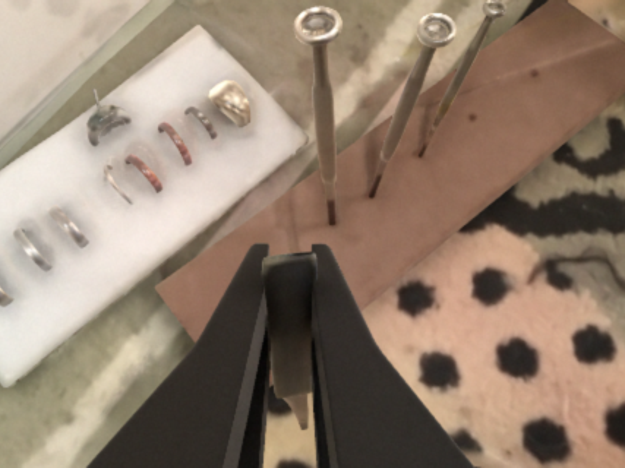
1. Distance from camera to the copper ring at (147, 174): does it exceed 200 millimetres? (yes/no)
Yes.
2. Depth of the silver ring at (116, 111) from the viewer? Answer in mm.
263 millimetres.
3. Would pixel (498, 392) be more than 300 millimetres from the camera in this shot? (yes/no)
No.
4. Would pixel (256, 54) be more than 200 millimetres from the camera in this shot? (yes/no)
Yes.
